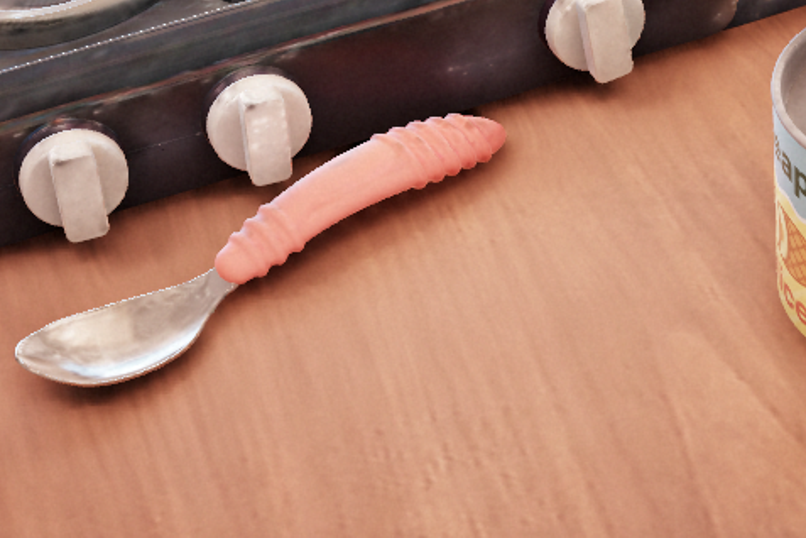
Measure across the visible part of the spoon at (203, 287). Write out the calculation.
Actual size: about 12.7 cm
Edges: (47, 378), (492, 120)
Size in the image = sqrt((492 - 47)^2 + (378 - 120)^2) = 514 px
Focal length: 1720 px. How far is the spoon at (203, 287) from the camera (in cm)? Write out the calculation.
Distance = focal length * actual size / size in the image = 1720 * 12.7 / 514 = 42.5 cm
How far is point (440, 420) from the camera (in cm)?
37.6
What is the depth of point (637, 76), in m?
0.46
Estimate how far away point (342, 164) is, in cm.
42.3
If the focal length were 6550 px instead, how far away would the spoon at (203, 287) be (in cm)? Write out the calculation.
Distance = focal length * actual size / size in the image = 6550 * 12.7 / 514 = 161.8 cm
